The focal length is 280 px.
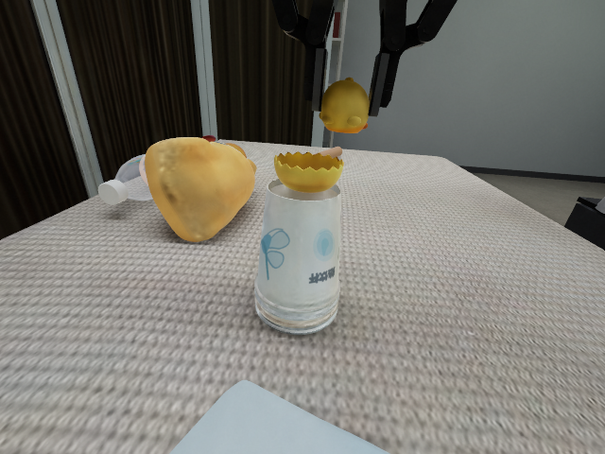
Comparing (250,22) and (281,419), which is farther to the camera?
(250,22)

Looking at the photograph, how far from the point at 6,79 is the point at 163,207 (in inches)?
13.64

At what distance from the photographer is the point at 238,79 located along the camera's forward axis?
117.7 cm

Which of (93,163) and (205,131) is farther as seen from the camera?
(205,131)

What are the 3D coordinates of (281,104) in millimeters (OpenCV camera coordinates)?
(-101, -581, 1336)

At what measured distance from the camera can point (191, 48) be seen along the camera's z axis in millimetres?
1004

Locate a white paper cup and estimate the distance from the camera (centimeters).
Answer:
(315, 245), 19.0 centimeters

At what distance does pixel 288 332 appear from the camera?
0.215 m

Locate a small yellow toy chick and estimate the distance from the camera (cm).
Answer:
[353,103], 18.4 cm

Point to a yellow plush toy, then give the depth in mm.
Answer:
(203, 183), 314 mm

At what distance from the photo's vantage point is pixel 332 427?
0.156 m

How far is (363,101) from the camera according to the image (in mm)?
187

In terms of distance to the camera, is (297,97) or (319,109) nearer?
(319,109)

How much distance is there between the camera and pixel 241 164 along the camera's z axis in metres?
0.370

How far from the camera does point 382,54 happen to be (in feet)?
0.579

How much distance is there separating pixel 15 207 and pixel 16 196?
0.057ft

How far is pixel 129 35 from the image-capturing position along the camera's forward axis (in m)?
0.667

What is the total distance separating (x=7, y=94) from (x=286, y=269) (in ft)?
1.715

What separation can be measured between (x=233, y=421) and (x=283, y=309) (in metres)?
0.074

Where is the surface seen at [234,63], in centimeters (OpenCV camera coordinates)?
(-27.5, -66.3, 114.3)
